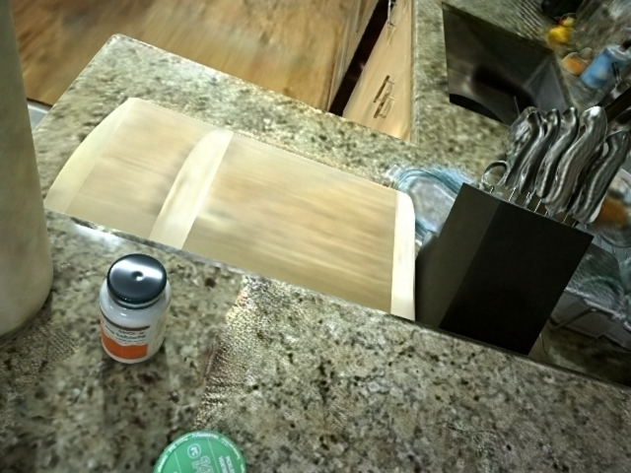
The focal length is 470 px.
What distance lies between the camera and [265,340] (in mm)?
451

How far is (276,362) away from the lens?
0.442 m

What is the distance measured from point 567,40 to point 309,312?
4.729 ft

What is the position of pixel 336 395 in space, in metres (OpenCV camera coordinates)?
(0.020, 0.150, 0.442)

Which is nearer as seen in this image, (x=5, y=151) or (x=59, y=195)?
(x=5, y=151)

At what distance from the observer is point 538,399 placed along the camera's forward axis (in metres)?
0.516

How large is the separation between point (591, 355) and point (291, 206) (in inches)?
20.70

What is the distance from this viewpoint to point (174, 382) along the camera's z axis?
40.1 centimetres

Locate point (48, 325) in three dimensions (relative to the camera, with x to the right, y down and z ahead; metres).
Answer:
(-0.224, 0.075, 0.394)

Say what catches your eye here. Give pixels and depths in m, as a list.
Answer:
- knife (529, 176): 0.560 m
- white bottle (142, 327): 0.344 m

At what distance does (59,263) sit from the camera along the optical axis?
1.404ft

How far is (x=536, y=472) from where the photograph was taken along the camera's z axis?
464mm

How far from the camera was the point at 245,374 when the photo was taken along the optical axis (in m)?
0.425

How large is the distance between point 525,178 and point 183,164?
450 millimetres

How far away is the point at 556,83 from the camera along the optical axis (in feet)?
4.480

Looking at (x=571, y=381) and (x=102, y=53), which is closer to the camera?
(x=571, y=381)

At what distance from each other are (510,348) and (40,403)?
1.672 ft

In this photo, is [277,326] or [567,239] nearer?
[277,326]
